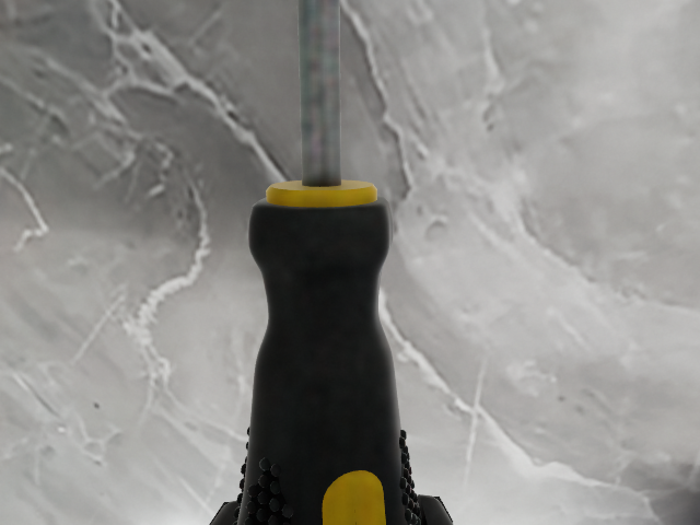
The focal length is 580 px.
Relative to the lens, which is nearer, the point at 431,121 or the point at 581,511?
the point at 431,121

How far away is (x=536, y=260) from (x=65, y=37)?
0.128 m

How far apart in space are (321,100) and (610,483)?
5.93 inches

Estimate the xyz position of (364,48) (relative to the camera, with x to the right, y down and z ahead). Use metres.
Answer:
(0.004, -0.052, 0.141)

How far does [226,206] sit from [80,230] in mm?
36

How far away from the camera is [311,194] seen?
2.57 inches

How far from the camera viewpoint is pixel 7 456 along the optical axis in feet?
0.495

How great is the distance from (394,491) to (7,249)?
0.386 ft

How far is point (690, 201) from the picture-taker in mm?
154

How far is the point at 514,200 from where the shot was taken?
0.150 meters

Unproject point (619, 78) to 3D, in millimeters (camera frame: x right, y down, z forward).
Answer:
(68, -47, 147)

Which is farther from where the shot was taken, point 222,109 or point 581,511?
point 581,511

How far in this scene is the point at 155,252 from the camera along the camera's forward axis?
0.145 metres

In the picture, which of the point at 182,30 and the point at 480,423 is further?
the point at 480,423

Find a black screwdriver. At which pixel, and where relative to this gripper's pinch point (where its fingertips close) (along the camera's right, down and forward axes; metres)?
(314, 442), offset (-0.001, -0.022, -0.026)

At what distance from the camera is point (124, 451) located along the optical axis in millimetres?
153

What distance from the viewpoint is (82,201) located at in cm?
14.2

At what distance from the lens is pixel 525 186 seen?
15.0 centimetres
